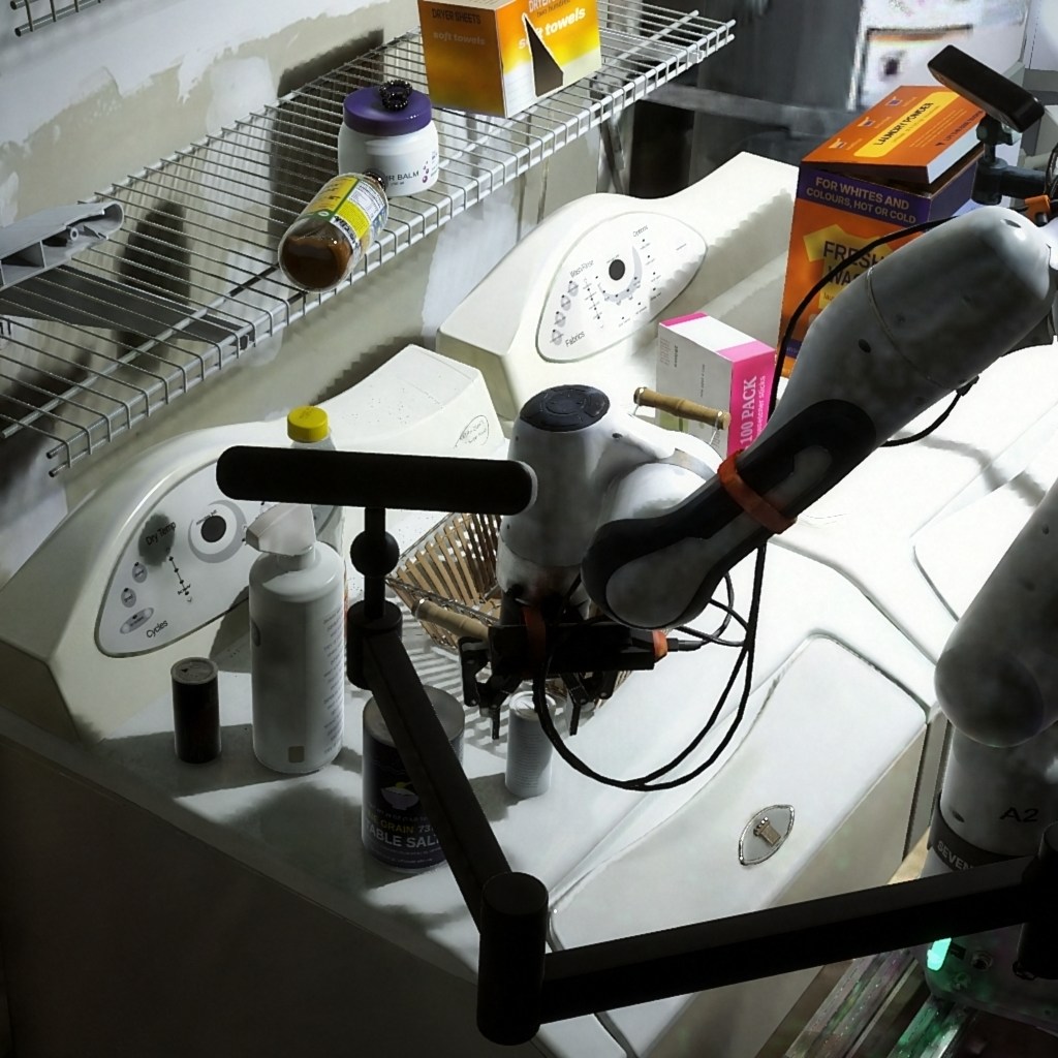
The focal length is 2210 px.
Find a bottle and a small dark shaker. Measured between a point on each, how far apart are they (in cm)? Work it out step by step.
Bottle: pixel (328, 262), depth ≈ 203.9 cm
Small dark shaker: pixel (197, 729), depth ≈ 195.6 cm
Offset in the image plane ≈ 43.7 cm
Depth offset = 203.9 - 195.6 = 8.3 cm
Distance = √(offset in the image plane² + depth offset²) = √(43.7² + 8.3²) = 44.5 cm
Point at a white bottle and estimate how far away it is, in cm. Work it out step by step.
Pixel: (292, 658)
Opposite edges: (251, 656), (344, 656)
Size in pixels = 344 - 251 = 93 px
Physical size ≈ 8.1 cm
Depth = focal length × physical size / size in pixels = 2210 × 8.1 / 93 = 192.5 cm
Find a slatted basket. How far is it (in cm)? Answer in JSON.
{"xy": [467, 622], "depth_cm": 194.9}
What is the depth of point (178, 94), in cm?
234.4
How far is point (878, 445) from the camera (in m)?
1.610
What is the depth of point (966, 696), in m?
1.704
